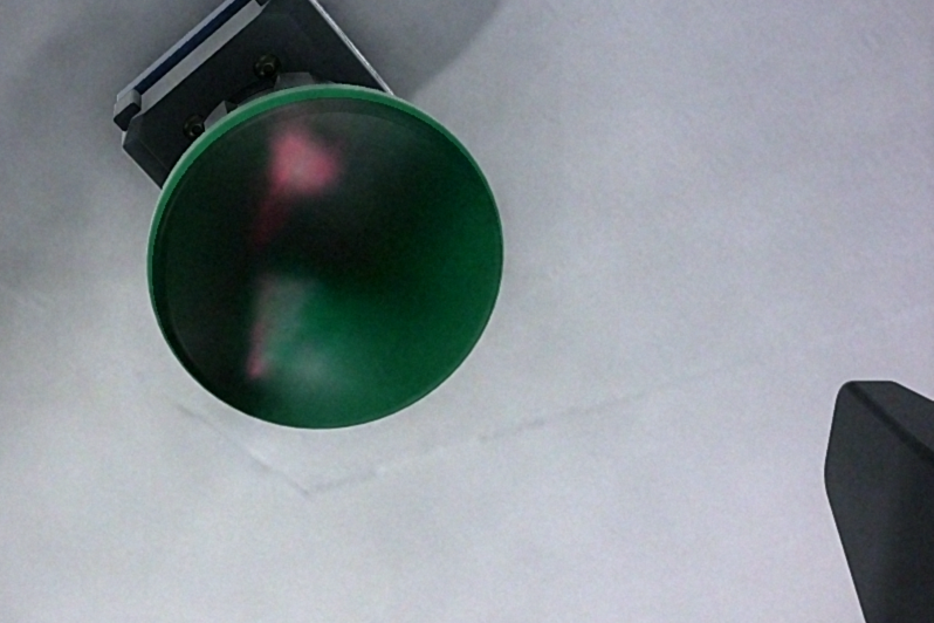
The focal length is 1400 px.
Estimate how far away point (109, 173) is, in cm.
22.7
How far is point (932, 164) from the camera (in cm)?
24.5
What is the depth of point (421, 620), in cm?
26.3
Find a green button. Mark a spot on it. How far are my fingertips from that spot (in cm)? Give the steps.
Where the fingertips would meet: pixel (324, 437), depth ≈ 11.8 cm
Green button: pixel (300, 161), depth ≈ 14.4 cm
Forward = object depth - fingertip depth = 14.4 - 11.8 = 2.6 cm
Right of the fingertips ≈ -0.3 cm
Down from the fingertips ≈ -2.5 cm
Total distance = √(forward² + right² + down²) = √(2.6² + (-0.3)² + (-2.5)²) = 3.6 cm
